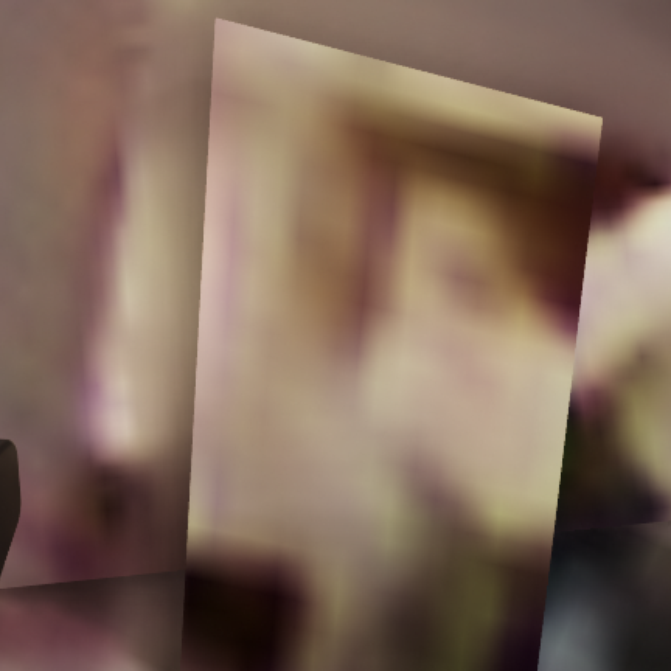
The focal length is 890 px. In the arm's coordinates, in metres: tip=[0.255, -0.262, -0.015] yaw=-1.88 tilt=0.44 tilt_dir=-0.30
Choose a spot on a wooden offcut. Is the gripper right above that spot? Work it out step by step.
Wooden offcut: at (354, 174)
Going straight down, the gripper lands at: (356, 480)
Gap right in the image ≈ -0.002 m
Gap up in the image ≈ 0.049 m
Image right, in the arm's axes = (cos(yaw), sin(yaw)) = (cos(-1.88), sin(-1.88)) = (-0.304, -0.953)
Image up, in the arm's axes = (-sin(yaw), cos(yaw)) = (0.953, -0.304)
Move = gap right × image right + gap up × image up = -0.002 × (-0.304, -0.953) + 0.049 × (0.953, -0.304) = (0.047, -0.013) m
New position = tip + move = (0.255, -0.262) + (0.047, -0.013) = (0.302, -0.275) m
Length of the move = √(0.047² + (-0.013)²) = 0.049 m
Lined up (within 0.02 m)? 0.049 ≥ 0.02, so no
